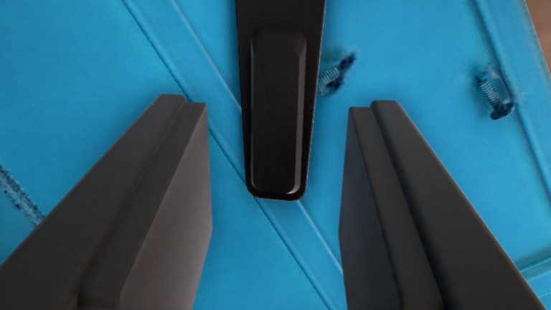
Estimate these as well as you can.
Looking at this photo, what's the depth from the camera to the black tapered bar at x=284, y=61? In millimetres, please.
About 77 mm.

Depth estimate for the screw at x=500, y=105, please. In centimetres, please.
About 8.4 cm.

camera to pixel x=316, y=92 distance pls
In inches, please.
About 3.2 in.

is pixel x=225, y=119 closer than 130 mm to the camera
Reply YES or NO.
YES.

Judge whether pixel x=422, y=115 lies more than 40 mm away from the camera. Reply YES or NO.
YES.

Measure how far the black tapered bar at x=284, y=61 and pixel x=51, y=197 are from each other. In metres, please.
About 0.052 m.

